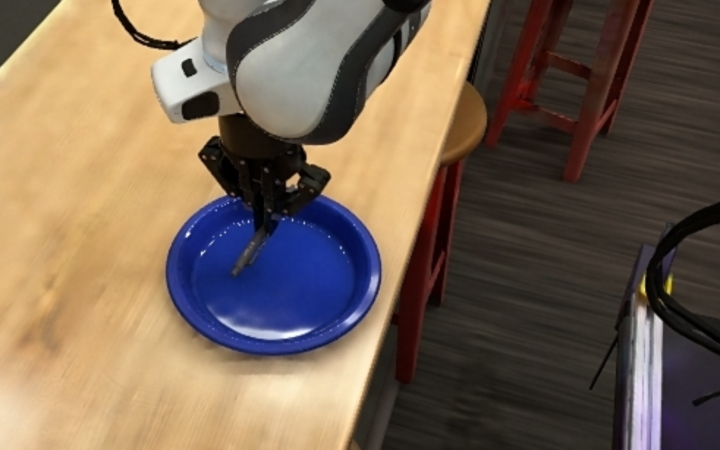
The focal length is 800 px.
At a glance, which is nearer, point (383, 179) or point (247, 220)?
point (247, 220)

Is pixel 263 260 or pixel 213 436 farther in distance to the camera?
pixel 263 260

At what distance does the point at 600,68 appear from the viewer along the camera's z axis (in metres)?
2.168

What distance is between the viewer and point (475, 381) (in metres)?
1.939

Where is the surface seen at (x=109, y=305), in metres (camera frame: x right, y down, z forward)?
(-0.256, 0.082, 0.797)

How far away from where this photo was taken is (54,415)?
0.711 metres

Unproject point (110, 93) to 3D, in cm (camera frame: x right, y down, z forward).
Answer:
(-32.2, -17.1, 101.8)

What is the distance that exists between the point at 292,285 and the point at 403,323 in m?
0.969

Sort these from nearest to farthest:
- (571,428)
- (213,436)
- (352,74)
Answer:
(352,74)
(213,436)
(571,428)

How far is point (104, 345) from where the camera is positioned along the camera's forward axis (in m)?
0.765

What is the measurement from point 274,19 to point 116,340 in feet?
1.366

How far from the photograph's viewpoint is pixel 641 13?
2.294 meters

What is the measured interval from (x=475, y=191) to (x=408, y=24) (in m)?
1.840

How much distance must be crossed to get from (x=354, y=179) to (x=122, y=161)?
27.6 cm

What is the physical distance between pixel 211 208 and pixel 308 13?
0.425m

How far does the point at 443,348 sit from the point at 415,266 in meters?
0.427

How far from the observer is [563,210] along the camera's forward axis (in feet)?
7.715

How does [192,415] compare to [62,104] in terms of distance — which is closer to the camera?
[192,415]

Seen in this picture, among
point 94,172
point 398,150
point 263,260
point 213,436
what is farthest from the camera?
point 398,150

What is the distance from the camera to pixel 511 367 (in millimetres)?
1976

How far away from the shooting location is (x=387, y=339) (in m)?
2.004

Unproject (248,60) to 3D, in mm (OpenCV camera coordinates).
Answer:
(-70, -103, 502)

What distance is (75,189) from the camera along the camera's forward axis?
90.0 centimetres
